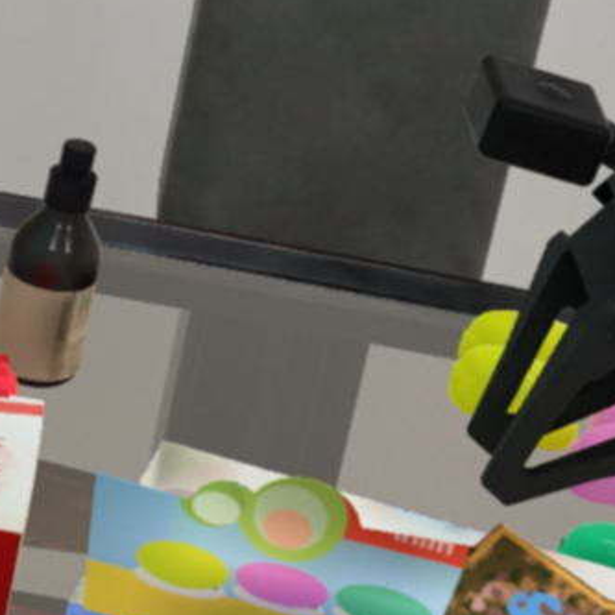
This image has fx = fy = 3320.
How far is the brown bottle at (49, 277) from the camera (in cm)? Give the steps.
True size ≈ 7.1 cm
Edge pixels: (27, 385), (62, 214)
Apparent size = √((62 - 27)² + (385 - 214)²) = 175 px
Depth = focal length · true size / apparent size = 3320 · 7.1 / 175 = 134.7 cm
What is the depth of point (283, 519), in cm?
108.2
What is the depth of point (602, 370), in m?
1.116
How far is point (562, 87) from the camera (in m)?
1.116
